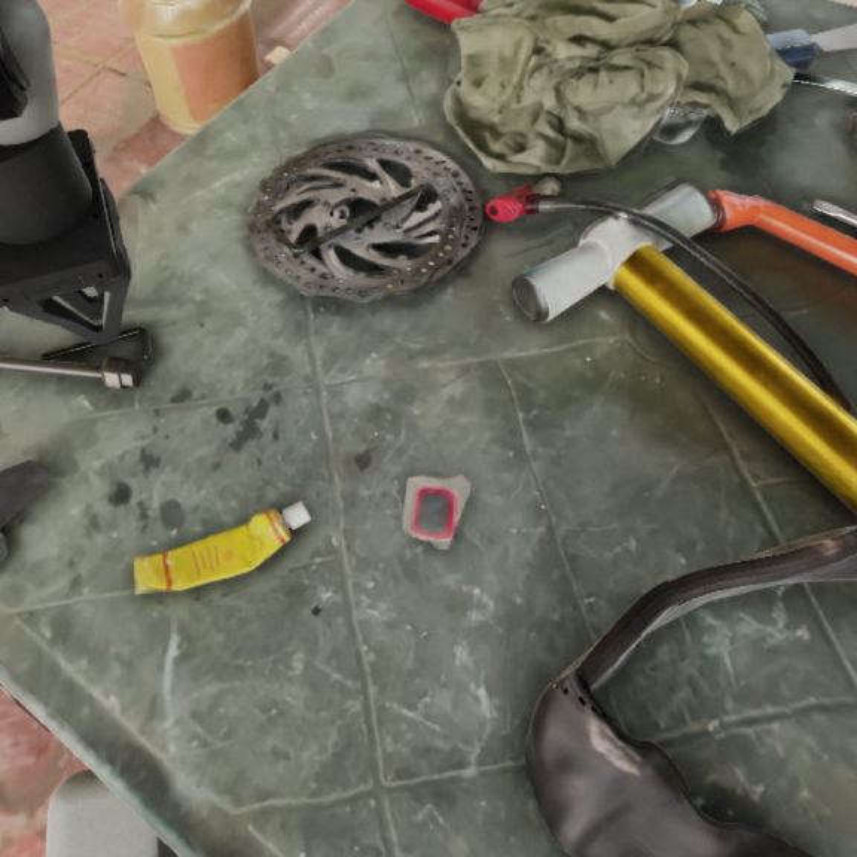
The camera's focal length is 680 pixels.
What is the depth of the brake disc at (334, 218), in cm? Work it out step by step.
Physical size: about 15.3 cm
Opposite edges: (250, 210), (462, 232)
Size in pixels = sqrt((462 - 250)^2 + (232 - 210)^2) = 213 px
Depth = focal length * physical size / size in pixels = 680 * 15.3 / 213 = 48.8 cm
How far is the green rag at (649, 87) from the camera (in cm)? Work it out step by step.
Physical size: about 24.9 cm
Opposite edges: (449, 87), (788, 87)
Size in pixels = 788 - 449 = 339 px
Depth = focal length * physical size / size in pixels = 680 * 24.9 / 339 = 49.9 cm
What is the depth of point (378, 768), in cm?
31.1
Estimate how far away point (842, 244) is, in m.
0.431
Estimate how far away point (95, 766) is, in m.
0.316
